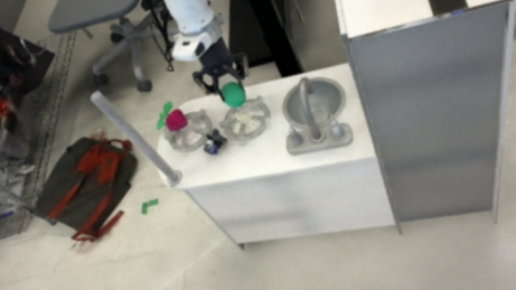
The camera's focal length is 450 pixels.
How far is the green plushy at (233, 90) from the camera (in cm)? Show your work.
Actual size: about 6.5 cm
Opposite edges: (233, 81), (233, 107)
Size in the image = 107 - 81 = 26 px
Depth = focal length * actual size / size in the image = 450 * 6.5 / 26 = 112.5 cm
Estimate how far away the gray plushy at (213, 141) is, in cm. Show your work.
Actual size: about 5.9 cm
Opposite edges: (205, 152), (220, 134)
Size in the image = sqrt((220 - 205)^2 + (152 - 134)^2) = 23 px
Depth = focal length * actual size / size in the image = 450 * 5.9 / 23 = 115.4 cm
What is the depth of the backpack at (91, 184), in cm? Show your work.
Actual size: about 32.1 cm
Opposite edges: (55, 164), (120, 201)
Size in the image = sqrt((120 - 55)^2 + (201 - 164)^2) = 75 px
Depth = focal length * actual size / size in the image = 450 * 32.1 / 75 = 192.6 cm
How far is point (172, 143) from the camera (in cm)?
126.5
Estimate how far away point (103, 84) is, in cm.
231.5
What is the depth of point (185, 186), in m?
1.17
